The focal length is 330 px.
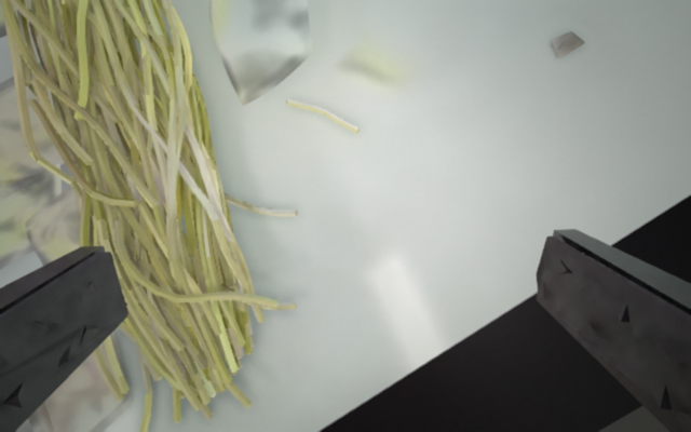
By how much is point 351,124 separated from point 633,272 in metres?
0.22

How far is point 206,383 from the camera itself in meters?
0.21

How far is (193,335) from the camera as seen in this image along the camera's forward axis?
21.2 centimetres

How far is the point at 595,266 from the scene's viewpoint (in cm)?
5.4

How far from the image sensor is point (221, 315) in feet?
0.72

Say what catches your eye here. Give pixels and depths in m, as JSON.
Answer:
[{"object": "small grey-brown chip", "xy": [569, 42], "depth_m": 0.264}]

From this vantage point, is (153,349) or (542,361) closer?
(153,349)

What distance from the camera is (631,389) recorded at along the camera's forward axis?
0.05 meters

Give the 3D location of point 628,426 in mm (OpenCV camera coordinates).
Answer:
(795, 589, 919)

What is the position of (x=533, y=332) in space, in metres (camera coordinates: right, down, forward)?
(0.549, 0.338, 0.954)

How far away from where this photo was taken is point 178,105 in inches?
8.25

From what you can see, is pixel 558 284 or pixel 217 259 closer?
pixel 558 284

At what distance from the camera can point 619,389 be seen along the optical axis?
0.93m

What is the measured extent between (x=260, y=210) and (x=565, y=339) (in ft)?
3.49

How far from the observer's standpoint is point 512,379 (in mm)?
933

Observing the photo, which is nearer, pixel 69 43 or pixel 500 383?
pixel 69 43

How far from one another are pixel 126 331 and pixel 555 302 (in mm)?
258

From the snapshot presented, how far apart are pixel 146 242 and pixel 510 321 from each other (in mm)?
1011
